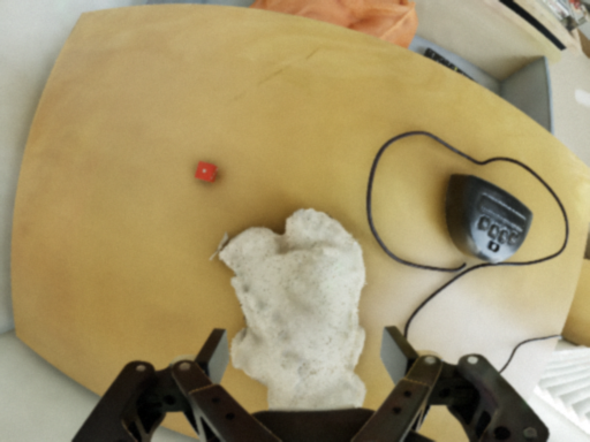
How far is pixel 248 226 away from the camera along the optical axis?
0.741 feet

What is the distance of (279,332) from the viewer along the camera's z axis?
0.496ft

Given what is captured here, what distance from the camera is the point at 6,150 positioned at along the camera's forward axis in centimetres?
22.0

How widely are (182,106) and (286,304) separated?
197mm

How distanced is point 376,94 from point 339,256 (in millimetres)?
155

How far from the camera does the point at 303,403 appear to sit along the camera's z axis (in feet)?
0.558

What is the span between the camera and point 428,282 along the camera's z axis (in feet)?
0.758

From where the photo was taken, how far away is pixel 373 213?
0.228m

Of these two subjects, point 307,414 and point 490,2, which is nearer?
point 307,414

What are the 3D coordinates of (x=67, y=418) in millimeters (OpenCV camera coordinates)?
(-291, 252, 188)

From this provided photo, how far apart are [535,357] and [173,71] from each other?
57.6 centimetres

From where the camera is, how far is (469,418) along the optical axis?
73 millimetres

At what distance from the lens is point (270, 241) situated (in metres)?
0.195

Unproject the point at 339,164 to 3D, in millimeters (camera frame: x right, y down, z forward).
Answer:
(38, -49, 225)

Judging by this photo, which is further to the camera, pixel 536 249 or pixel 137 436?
pixel 536 249

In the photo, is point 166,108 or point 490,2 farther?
point 490,2

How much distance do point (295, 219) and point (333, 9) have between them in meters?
0.340
